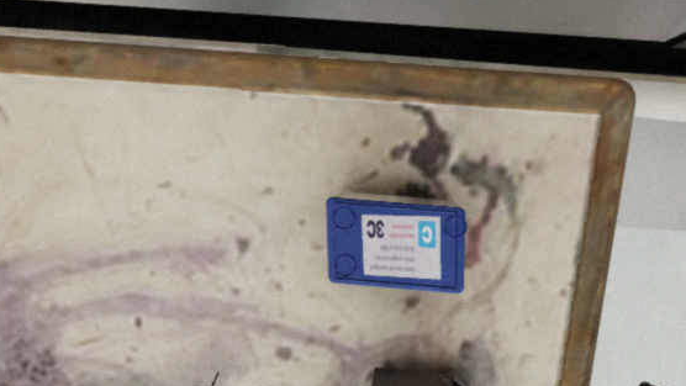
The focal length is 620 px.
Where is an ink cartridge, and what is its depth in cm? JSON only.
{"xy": [363, 243], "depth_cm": 19.4}
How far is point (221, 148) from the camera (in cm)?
23.0
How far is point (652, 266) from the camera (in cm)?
91.8
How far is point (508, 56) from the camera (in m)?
0.75
